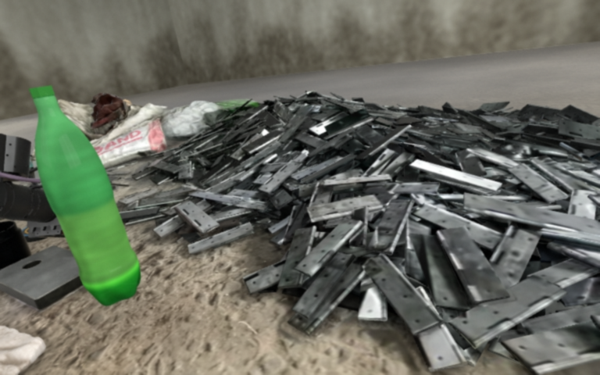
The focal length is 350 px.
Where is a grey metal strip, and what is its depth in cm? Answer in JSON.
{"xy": [380, 237], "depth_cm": 50.5}
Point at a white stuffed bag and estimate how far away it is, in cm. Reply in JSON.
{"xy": [177, 127], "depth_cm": 137.0}
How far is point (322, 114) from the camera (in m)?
1.020
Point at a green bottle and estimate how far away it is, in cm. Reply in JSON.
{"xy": [69, 178], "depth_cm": 44.2}
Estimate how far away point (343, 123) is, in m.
0.905
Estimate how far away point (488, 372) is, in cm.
34.0
